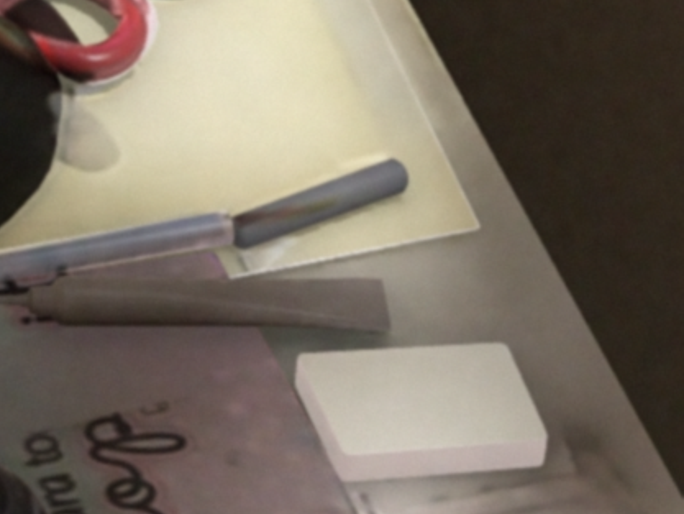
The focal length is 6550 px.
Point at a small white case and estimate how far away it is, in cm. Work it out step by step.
Pixel: (373, 406)
Edge pixels: (310, 418), (533, 404)
Apparent span = sqrt((533 - 310)^2 + (418 - 404)^2) = 223 px
Actual span ≈ 6.6 cm
Distance from the camera = focal length * actual span / apparent span = 6550 * 6.6 / 223 = 193.9 cm
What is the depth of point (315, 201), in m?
2.004
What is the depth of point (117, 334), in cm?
197.2
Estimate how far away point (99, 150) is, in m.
2.031
